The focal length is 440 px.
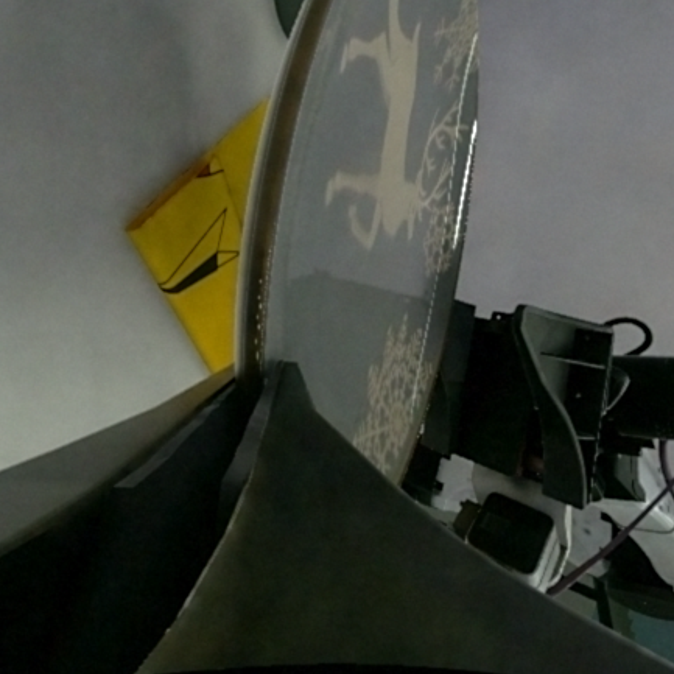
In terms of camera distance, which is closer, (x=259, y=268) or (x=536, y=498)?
(x=259, y=268)

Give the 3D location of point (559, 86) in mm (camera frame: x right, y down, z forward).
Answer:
(372, -427, 677)

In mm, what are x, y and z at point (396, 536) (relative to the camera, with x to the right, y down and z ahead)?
(3, 11, 29)

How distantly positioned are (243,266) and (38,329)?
0.173 metres

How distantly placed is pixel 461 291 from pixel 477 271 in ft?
0.165

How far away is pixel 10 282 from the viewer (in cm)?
17.5

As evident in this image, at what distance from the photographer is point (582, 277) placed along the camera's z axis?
30.62 inches

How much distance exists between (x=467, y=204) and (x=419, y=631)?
25.6cm

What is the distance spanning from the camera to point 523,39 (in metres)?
0.668

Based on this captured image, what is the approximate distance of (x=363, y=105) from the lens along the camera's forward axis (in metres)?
0.116

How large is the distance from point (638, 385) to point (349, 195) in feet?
0.948

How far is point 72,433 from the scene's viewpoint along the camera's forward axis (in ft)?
0.773

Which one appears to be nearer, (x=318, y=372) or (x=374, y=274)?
(x=318, y=372)

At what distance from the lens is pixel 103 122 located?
0.602ft

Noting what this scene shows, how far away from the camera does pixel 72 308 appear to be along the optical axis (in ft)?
0.679

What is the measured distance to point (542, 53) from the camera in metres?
0.667

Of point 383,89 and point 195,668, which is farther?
point 383,89
